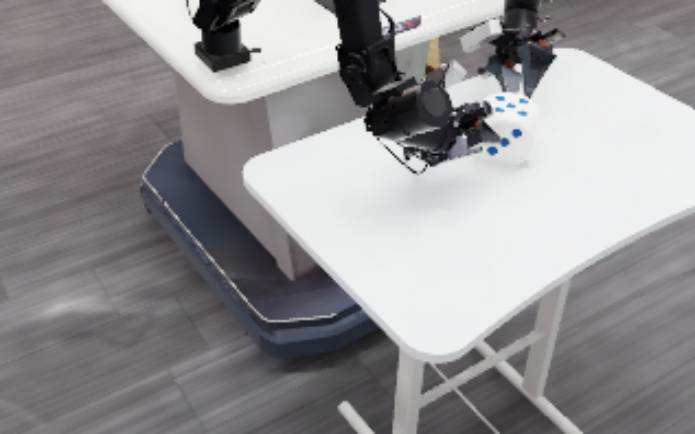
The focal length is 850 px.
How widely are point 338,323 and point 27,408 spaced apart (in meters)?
0.650

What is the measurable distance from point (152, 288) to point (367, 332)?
0.535 metres

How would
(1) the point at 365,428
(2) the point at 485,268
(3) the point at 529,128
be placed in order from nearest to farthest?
(2) the point at 485,268 < (3) the point at 529,128 < (1) the point at 365,428

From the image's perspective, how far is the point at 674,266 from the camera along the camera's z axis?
211.0 centimetres

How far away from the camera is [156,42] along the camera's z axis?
4.631 feet

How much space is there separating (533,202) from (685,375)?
2.791 feet

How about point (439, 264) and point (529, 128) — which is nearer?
point (439, 264)

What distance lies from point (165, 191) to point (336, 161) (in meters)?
0.893

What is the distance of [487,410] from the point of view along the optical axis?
1.759 meters

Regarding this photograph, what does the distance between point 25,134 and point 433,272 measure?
5.801 feet

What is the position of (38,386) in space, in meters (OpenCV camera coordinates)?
(-0.640, 0.350, 1.776)

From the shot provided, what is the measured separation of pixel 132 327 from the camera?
75.15 inches

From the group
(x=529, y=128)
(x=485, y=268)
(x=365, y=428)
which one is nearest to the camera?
(x=485, y=268)

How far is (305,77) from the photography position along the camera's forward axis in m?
1.350

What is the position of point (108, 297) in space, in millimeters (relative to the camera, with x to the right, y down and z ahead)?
(-554, 184, 1980)

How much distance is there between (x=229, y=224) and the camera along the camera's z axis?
1979 mm

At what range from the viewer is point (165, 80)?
2744mm

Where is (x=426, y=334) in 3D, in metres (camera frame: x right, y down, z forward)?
(0.093, 0.138, 1.018)

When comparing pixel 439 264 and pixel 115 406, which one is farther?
pixel 115 406

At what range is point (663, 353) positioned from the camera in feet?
6.201

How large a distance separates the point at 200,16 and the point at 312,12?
0.289m

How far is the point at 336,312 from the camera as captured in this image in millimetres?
1771
